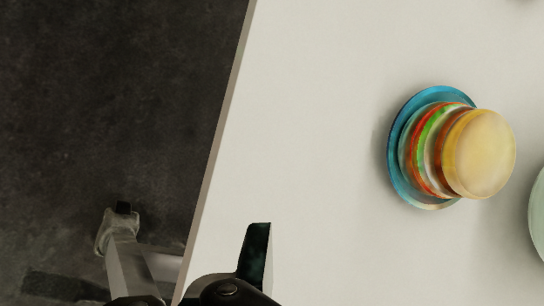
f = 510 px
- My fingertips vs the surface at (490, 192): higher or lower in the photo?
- Lower.
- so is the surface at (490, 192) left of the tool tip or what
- No.
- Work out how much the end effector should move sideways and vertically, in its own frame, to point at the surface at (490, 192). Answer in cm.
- 9.5 cm right, 5.2 cm down.
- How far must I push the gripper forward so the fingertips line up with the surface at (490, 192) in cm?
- 18.0 cm.
